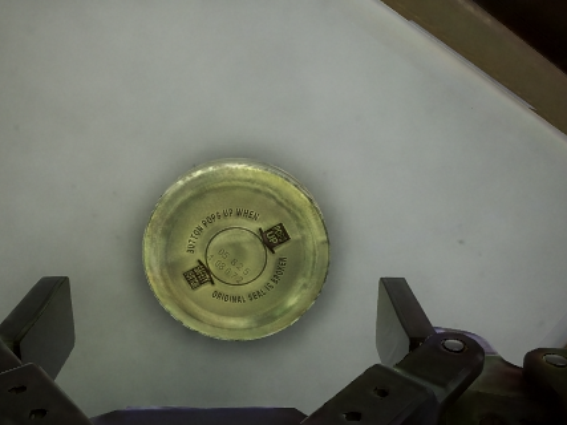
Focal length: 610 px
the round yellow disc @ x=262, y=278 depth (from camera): 8 inches
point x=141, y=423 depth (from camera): 4 inches
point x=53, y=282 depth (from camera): 6 inches
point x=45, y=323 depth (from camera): 6 inches
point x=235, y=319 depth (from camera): 9 inches
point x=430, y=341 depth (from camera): 5 inches
